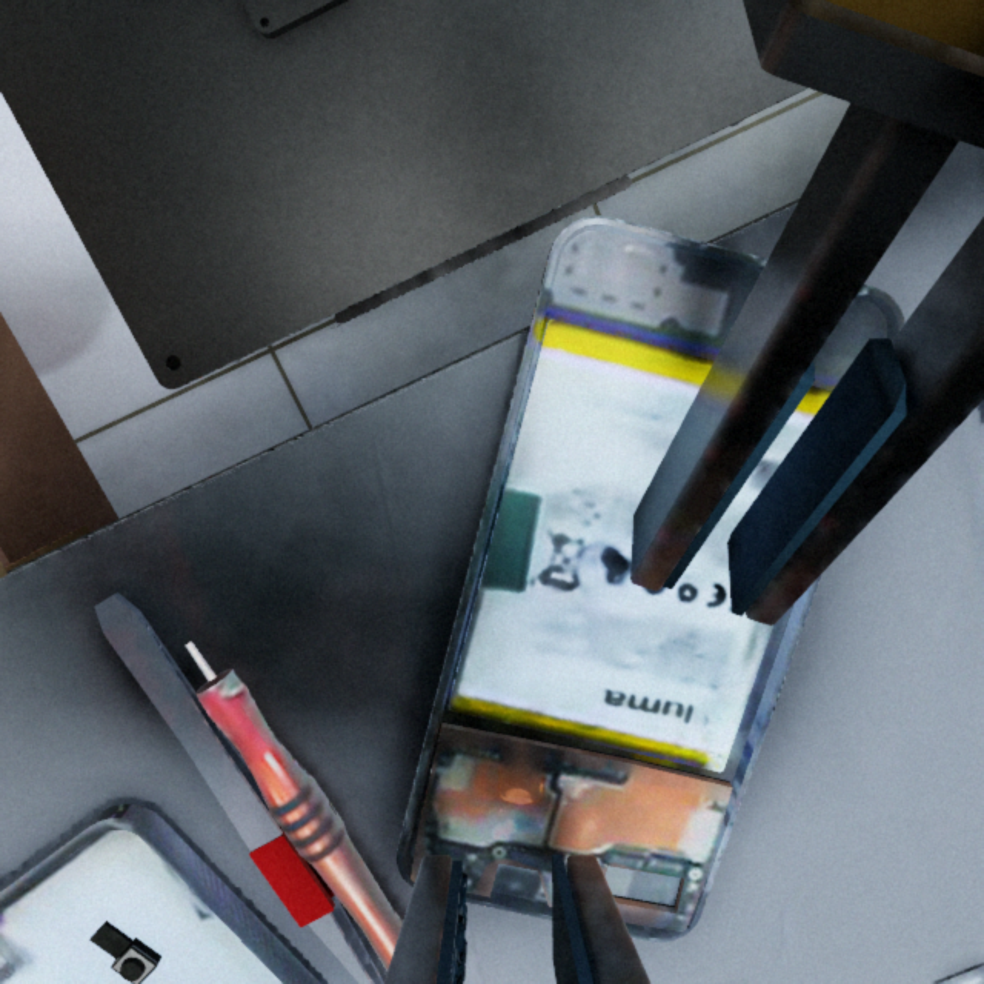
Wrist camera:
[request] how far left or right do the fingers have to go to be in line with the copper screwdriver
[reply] About 1.6 in left, I think.
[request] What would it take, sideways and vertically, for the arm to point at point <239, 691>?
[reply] 2.3 in left and 1.6 in up in the gripper's own frame.
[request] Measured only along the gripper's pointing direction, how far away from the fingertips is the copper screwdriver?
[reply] About 0.8 in, forward only.
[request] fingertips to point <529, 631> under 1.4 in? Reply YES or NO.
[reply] NO
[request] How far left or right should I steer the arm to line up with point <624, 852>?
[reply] Roughly 1.1 in right for point <624, 852>.
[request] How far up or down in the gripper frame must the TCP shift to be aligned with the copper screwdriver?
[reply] Just 0.4 in up.
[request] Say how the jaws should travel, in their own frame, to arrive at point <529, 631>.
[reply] The fingertips will meet point <529, 631> after a gripper-frame move of 0.2 in right, 2.1 in up and 0.3 in forward.
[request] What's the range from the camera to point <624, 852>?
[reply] Approximately 7.3 in.
